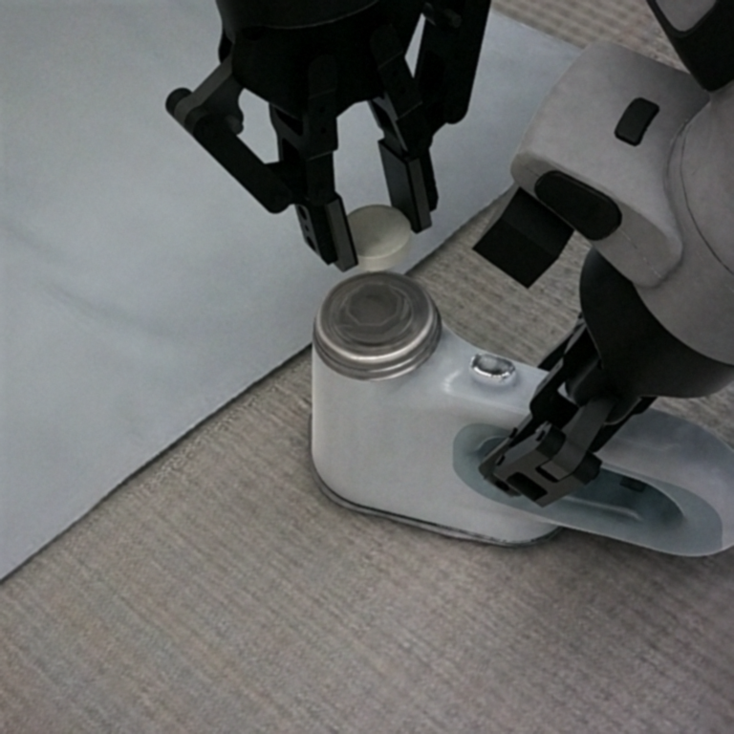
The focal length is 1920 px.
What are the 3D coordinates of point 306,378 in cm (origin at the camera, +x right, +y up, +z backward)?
(-3.0, -0.6, -93.4)

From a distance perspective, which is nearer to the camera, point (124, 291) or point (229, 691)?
point (229, 691)

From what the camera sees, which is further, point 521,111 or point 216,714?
point 521,111

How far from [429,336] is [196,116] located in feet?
0.545

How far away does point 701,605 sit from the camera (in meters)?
0.833

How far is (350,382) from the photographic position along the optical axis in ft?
2.691

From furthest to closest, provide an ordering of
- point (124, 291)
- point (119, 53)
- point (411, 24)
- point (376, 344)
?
point (119, 53), point (124, 291), point (376, 344), point (411, 24)

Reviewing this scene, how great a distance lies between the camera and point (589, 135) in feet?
2.169

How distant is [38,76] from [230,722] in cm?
43.1

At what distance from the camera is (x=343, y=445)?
33.56 inches

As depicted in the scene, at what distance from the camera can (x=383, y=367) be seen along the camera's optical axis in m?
0.811

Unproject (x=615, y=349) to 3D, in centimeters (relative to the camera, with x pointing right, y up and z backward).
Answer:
(9.1, 0.7, -70.9)

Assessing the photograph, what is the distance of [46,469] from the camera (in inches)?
35.88

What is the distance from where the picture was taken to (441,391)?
819 millimetres

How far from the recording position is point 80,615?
2.829 feet

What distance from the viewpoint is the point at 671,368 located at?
69.9 cm

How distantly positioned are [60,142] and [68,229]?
0.218 feet

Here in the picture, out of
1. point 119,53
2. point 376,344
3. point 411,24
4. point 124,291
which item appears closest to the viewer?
point 411,24

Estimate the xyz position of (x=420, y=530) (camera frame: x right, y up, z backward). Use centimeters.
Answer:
(2.4, -7.4, -87.2)

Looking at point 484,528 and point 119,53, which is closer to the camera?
point 484,528

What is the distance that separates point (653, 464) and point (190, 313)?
0.280 meters

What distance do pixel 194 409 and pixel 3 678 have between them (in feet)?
0.524

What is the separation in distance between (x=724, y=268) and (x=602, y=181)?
5.2 centimetres
